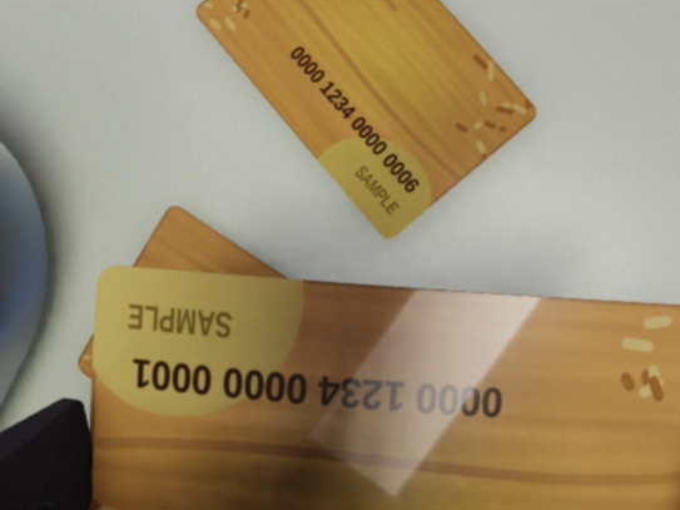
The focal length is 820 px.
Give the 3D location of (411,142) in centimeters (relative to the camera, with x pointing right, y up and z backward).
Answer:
(1.9, 3.0, -21.7)

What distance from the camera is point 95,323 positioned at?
113 millimetres

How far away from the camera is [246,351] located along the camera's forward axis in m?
0.111

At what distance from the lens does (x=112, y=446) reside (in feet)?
0.367

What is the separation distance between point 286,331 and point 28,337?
0.130 m

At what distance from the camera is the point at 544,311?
10.8cm

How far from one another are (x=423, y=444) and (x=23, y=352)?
0.146 meters

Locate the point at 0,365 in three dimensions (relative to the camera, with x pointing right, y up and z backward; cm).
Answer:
(-8.9, -2.9, -20.1)

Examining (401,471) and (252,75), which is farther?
(252,75)

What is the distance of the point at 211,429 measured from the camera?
0.111 meters

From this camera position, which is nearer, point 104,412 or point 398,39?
point 104,412

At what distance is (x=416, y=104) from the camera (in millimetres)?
218

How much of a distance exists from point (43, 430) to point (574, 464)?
0.070 meters

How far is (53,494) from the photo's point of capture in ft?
0.322

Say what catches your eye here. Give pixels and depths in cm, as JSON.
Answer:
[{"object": "wood-patterned credit card", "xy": [395, 481], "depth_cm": 10.9}]

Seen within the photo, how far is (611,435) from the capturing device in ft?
0.350

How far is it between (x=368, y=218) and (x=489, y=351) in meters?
0.112

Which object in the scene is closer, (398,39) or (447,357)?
(447,357)
